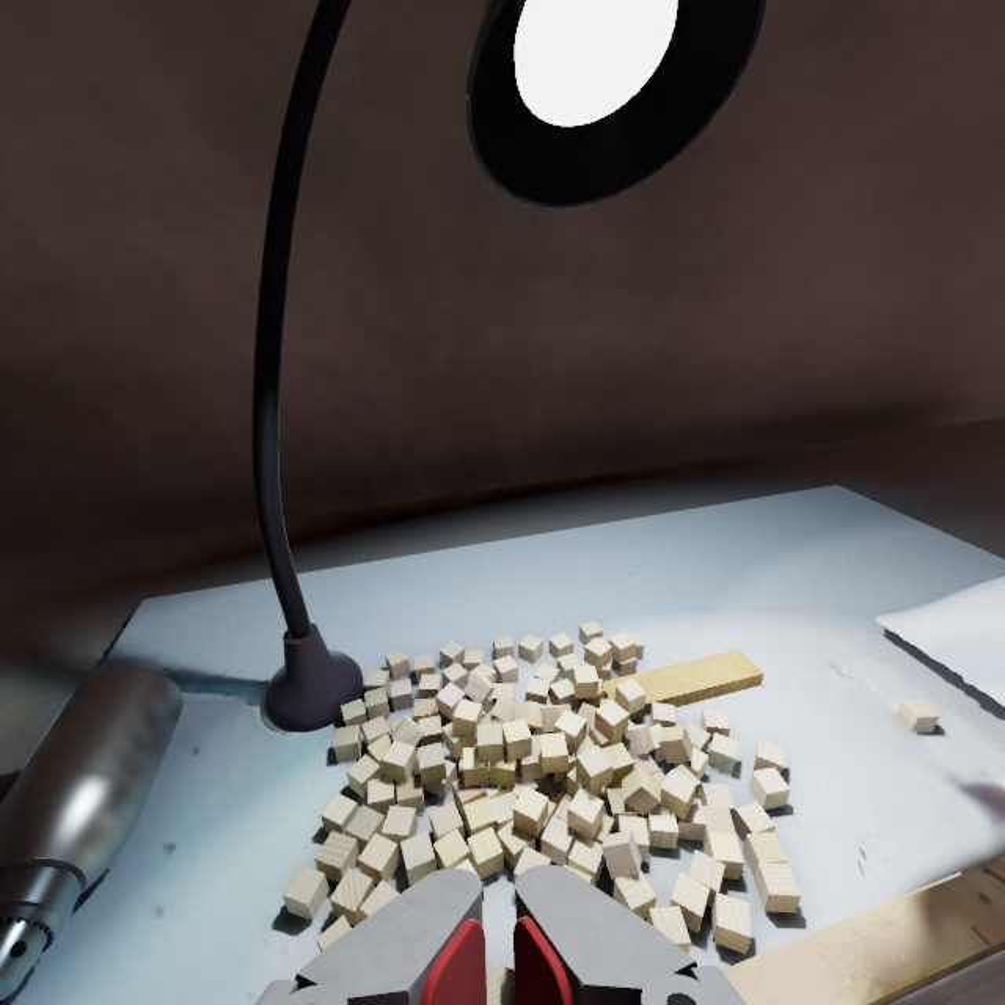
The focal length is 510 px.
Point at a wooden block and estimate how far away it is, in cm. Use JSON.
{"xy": [347, 894], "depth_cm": 17.0}
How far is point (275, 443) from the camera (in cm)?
22.0
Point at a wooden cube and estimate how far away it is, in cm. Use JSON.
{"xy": [580, 811], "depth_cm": 18.3}
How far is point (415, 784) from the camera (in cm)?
20.5
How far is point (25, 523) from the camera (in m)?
0.566
